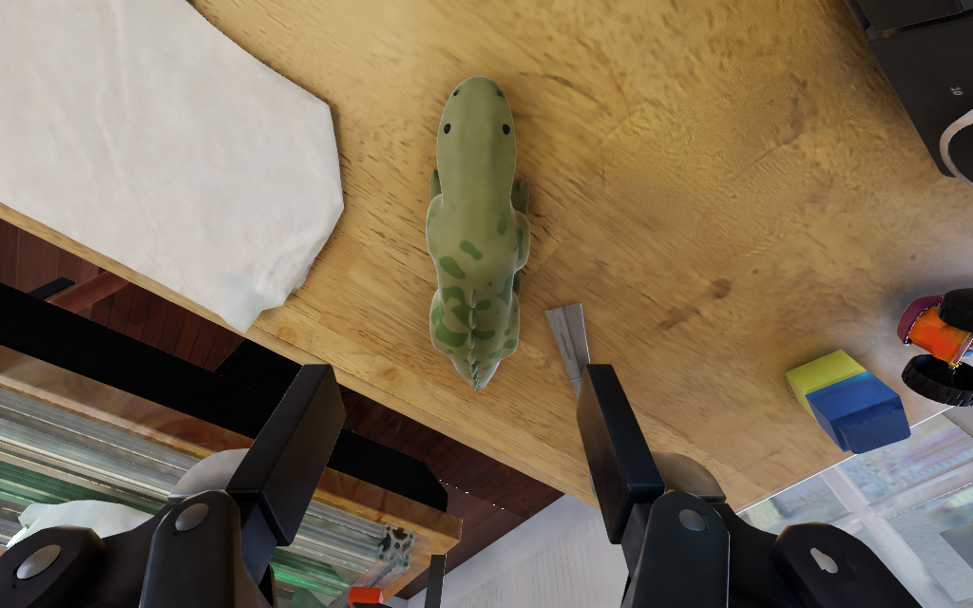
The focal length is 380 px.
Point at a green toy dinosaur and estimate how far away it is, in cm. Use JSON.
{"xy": [469, 259], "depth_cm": 14.0}
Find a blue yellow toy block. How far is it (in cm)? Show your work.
Position in the image: (844, 408)
Edge pixels: (845, 379), (873, 449)
Apparent size = √((873 - 845)² + (449 - 379)²) = 75 px
Actual size ≈ 3.9 cm
Distance from the camera = focal length · actual size / apparent size = 380 · 3.9 / 75 = 19.8 cm
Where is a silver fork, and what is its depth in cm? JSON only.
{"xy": [574, 329], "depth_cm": 22.0}
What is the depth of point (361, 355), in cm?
23.9
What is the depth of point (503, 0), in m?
0.14
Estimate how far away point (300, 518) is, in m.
0.09
